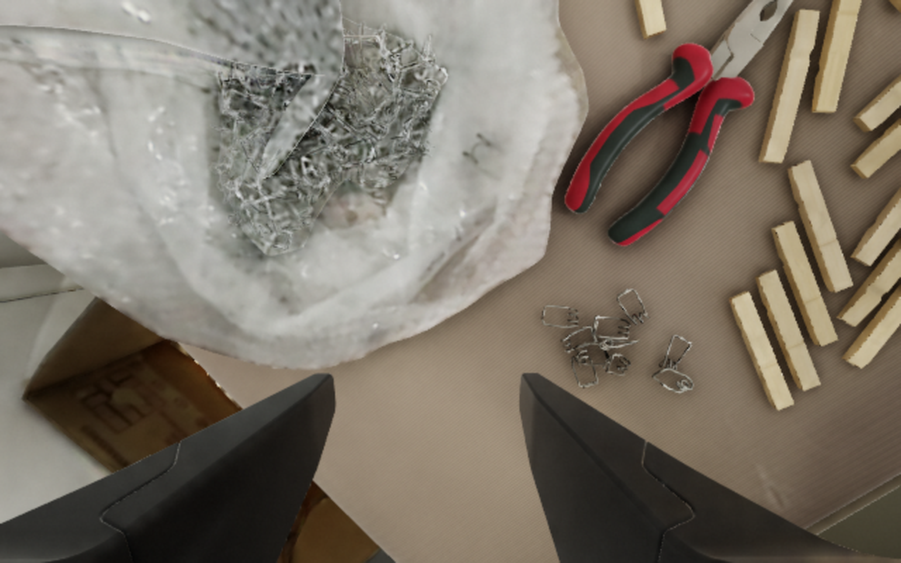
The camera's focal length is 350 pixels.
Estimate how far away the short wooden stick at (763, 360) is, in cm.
21.3
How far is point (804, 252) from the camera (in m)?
0.194
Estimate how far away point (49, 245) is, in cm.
14.4
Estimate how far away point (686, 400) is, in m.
0.216
